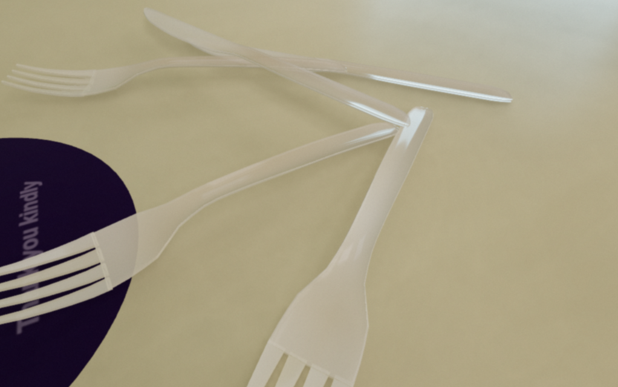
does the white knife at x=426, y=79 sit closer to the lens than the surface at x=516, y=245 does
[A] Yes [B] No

B

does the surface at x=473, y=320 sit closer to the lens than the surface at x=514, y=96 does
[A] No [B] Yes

B

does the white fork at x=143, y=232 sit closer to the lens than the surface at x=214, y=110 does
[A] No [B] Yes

B

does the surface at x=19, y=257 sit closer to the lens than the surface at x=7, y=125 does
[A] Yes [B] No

A

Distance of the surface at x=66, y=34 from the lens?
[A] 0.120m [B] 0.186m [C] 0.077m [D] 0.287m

B

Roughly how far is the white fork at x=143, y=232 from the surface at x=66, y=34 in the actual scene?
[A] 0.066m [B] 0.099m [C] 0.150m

C

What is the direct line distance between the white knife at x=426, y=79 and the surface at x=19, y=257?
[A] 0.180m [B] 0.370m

A

